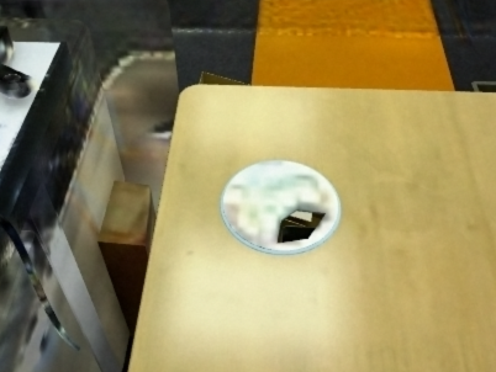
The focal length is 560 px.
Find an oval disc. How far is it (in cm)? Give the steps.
Pixel: (260, 221)
Opposite edges: (223, 206), (337, 206)
Apparent size = 337 - 223 = 114 px
Actual size: about 8.9 cm
Distance = focal length * actual size / apparent size = 560 * 8.9 / 114 = 43.7 cm
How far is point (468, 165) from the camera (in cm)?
46.1
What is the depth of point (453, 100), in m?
0.512
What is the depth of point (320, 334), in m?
0.370
